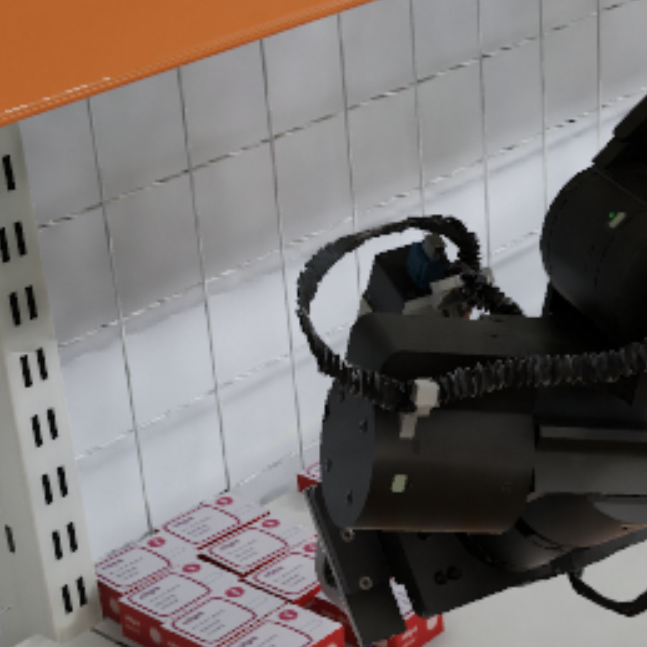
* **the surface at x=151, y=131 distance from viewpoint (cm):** 102.0
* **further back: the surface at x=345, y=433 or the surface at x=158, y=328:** surface at x=158, y=328
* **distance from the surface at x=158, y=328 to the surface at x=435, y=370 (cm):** 47.9
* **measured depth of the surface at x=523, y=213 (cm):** 128.6
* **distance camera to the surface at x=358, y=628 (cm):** 71.2
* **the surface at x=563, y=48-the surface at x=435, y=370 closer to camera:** surface at x=435, y=370
